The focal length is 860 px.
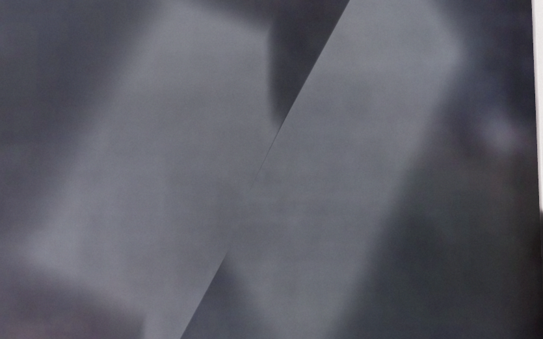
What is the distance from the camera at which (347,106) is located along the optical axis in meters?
0.09

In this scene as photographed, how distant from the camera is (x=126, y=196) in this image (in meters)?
0.09

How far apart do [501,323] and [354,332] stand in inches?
0.61

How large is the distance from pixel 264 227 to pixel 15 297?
0.090ft

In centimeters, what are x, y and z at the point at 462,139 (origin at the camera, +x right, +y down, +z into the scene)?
(2.1, -0.3, 9.4)

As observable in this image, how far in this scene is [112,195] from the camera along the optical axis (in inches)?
3.62

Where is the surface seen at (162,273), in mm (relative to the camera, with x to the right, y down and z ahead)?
(-12, 11, 92)

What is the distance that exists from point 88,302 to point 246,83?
0.03 m

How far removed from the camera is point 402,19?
94mm

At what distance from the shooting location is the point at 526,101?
0.09 metres

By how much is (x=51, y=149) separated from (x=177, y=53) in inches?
0.67

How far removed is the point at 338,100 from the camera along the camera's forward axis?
0.09 m

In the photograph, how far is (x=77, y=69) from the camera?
0.304 ft

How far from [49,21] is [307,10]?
0.03 metres

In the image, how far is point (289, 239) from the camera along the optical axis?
3.64 inches

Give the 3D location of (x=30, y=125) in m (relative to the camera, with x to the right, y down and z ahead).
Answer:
(-0.026, -0.005, 0.092)

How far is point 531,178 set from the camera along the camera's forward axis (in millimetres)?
93

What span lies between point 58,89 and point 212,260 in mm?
25
